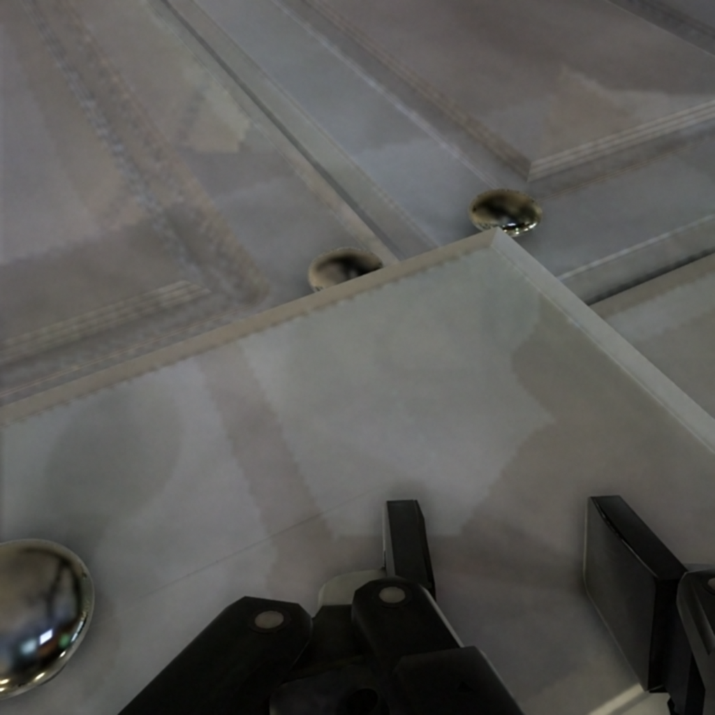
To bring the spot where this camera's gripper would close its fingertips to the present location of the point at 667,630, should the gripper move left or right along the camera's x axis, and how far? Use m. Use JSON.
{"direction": "right", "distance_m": 0.021}

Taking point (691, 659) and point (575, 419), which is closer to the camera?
point (691, 659)

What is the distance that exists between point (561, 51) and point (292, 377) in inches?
13.89

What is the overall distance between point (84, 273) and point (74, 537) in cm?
18.4

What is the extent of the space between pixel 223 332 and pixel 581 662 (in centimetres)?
12.9

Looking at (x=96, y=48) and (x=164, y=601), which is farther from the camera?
(x=96, y=48)

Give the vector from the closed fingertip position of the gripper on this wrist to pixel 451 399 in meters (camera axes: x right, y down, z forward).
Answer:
(-0.006, -0.027, 0.037)

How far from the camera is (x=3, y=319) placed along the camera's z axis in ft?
1.037

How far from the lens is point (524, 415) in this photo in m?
0.198

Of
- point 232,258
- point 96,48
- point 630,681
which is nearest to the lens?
point 630,681

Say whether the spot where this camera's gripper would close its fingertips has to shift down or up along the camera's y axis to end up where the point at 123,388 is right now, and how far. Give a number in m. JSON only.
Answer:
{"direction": "up", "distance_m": 0.030}

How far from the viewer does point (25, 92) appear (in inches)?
17.70

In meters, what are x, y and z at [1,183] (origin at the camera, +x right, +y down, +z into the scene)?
(-0.175, -0.086, 0.385)

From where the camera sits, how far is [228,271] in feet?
1.118

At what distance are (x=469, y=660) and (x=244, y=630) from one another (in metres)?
0.033

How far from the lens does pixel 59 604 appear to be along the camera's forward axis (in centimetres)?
14.2

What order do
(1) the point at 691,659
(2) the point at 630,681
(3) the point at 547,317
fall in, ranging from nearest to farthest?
(1) the point at 691,659 → (2) the point at 630,681 → (3) the point at 547,317

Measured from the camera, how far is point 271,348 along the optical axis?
0.217 metres

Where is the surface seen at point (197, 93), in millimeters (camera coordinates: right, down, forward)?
(-91, -150, 445)

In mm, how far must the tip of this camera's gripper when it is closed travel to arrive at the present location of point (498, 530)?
10

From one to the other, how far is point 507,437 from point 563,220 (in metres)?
0.188

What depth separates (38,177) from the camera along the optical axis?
38.8 cm

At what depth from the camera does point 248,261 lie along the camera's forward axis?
0.340 m

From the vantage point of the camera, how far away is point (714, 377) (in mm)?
286

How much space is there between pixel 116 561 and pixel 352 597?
0.068 metres

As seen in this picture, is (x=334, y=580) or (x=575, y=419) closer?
(x=334, y=580)

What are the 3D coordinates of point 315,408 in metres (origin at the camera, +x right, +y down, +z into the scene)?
(-0.011, 0.013, 0.201)
